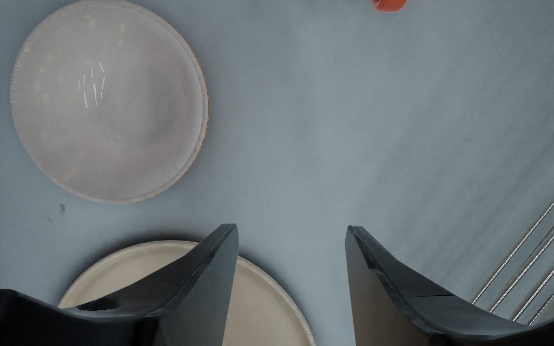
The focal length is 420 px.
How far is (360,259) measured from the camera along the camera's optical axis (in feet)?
0.395

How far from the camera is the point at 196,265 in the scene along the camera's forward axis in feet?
0.339

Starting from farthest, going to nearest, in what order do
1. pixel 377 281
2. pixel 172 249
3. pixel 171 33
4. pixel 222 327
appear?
pixel 172 249
pixel 171 33
pixel 222 327
pixel 377 281

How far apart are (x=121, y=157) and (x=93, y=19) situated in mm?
90

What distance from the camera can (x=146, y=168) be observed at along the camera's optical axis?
28.4 centimetres

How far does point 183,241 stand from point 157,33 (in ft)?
0.465

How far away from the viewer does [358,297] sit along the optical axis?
0.125 metres

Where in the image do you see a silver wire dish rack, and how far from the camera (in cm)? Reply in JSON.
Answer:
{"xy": [504, 263], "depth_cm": 27.6}

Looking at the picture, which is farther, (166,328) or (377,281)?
(377,281)

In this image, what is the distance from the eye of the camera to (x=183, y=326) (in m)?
0.084

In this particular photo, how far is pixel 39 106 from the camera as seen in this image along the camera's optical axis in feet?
0.870

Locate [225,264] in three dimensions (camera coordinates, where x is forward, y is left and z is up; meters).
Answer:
(0.129, 0.016, -0.028)

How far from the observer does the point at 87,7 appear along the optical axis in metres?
0.240

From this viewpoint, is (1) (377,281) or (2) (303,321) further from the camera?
(2) (303,321)

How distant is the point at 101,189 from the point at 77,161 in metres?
0.029

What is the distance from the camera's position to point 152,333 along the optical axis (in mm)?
68

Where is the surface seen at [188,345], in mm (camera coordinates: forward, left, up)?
(90, 19, -37)

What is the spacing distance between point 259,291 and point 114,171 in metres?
0.134
